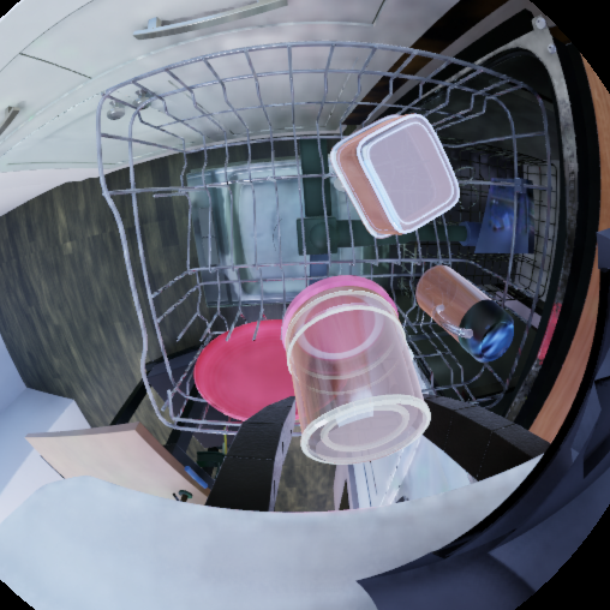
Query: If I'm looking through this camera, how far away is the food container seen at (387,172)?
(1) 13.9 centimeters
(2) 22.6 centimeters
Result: (2) 22.6 centimeters
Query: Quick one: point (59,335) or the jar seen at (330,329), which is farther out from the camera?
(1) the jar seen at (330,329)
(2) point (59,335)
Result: (2) point (59,335)
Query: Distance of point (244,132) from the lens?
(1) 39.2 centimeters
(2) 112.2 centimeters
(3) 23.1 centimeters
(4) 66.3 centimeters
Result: (4) 66.3 centimeters
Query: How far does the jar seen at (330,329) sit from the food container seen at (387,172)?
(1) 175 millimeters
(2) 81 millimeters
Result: (1) 175 millimeters
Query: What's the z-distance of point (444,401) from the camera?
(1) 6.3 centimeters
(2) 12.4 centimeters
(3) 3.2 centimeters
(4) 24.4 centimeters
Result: (2) 12.4 centimeters
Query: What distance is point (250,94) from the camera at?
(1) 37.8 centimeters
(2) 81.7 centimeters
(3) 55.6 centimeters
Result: (1) 37.8 centimeters
